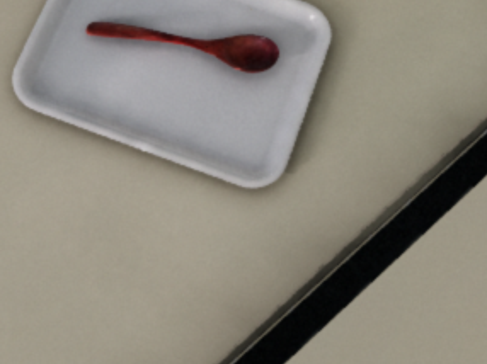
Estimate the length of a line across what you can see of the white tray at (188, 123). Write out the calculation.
Real size ≈ 26.0 cm
Opposite edges: (42, 10), (307, 107)
Apparent size = √((307 − 42)² + (107 − 10)²) = 282 px
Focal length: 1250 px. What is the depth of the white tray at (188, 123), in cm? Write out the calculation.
Depth = focal length × real size / apparent size = 1250 × 26.0 / 282 = 115.2 cm
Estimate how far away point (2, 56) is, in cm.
114.5
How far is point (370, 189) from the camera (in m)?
1.134
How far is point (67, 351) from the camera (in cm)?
103.5
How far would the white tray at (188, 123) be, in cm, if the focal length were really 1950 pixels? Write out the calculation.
Depth = focal length × real size / apparent size = 1950 × 26.0 / 282 = 179.8 cm
